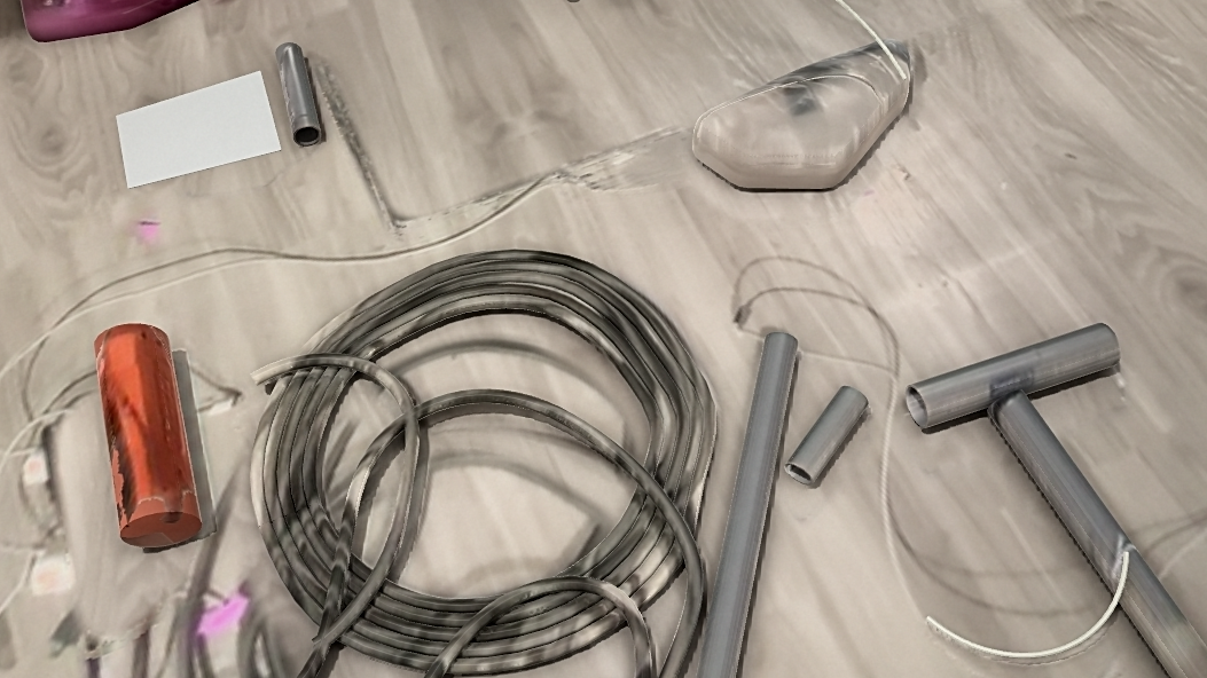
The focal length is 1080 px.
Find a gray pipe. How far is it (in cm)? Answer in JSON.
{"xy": [292, 70], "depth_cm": 98.3}
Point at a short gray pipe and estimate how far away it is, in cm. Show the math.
Position in the image: (853, 399)
Edges: (795, 479), (857, 390)
Size in pixels = √((857 - 795)² + (479 - 390)²) = 108 px
Physical size ≈ 7.9 cm
Distance = focal length · physical size / size in pixels = 1080 · 7.9 / 108 = 79.0 cm
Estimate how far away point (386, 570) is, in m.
0.758
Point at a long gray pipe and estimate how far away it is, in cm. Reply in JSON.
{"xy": [721, 609], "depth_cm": 71.7}
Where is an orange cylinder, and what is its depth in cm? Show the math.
Position in the image: (150, 466)
Edges: (132, 323), (163, 546)
Size in pixels = √((163 - 132)² + (546 - 323)²) = 225 px
Physical size ≈ 17.6 cm
Distance = focal length · physical size / size in pixels = 1080 · 17.6 / 225 = 84.5 cm
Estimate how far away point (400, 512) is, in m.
0.772
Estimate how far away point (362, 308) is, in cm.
87.0
